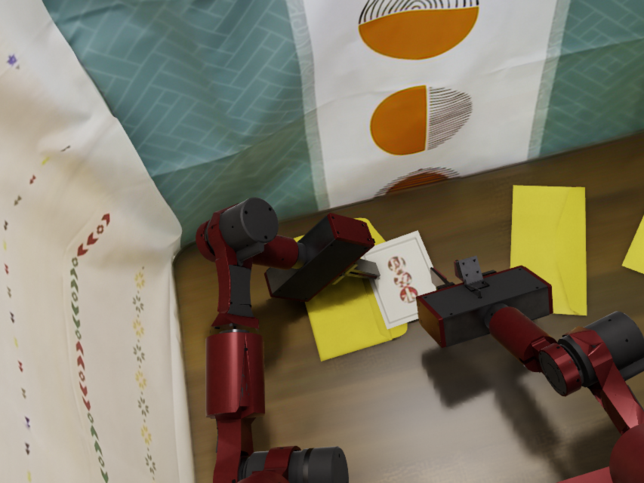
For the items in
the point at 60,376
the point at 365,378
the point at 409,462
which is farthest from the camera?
the point at 365,378

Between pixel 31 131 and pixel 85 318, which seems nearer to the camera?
pixel 31 131

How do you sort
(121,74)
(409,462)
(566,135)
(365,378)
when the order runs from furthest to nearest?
1. (566,135)
2. (365,378)
3. (409,462)
4. (121,74)

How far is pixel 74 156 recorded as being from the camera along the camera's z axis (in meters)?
0.940

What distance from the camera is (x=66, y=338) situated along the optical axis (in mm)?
913

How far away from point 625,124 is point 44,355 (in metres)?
0.943

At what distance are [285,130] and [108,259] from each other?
0.304m

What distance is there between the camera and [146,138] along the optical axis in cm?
100.9

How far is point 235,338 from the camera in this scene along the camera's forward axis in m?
0.925

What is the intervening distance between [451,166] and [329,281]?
290 millimetres

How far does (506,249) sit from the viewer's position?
47.86 inches

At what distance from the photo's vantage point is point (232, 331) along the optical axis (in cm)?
94.5

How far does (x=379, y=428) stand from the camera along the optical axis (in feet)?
3.648

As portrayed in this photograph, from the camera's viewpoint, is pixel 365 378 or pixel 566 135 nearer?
pixel 365 378

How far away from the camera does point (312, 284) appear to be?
1159mm

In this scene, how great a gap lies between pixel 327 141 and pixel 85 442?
56.1 centimetres

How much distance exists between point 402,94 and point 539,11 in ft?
0.685

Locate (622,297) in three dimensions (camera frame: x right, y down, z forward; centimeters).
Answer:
(43.9, 8.2, 114.7)

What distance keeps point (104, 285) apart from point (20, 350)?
0.948ft

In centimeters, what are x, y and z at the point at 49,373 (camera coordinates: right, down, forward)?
(-29.0, 14.0, 82.9)

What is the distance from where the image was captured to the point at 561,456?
3.456 feet

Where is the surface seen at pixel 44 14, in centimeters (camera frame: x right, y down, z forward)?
(-29.2, -23.8, 81.9)

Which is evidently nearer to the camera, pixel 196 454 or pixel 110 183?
pixel 110 183
